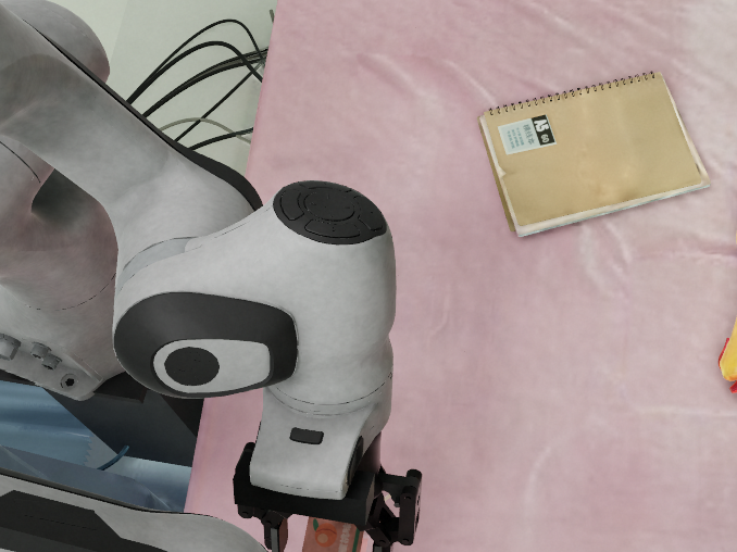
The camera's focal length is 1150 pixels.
The real-world length of the brown spiral notebook at pixel (539, 190) comes to approximately 22cm.
Looking through the camera, the brown spiral notebook at pixel (539, 190) is about 123cm away.
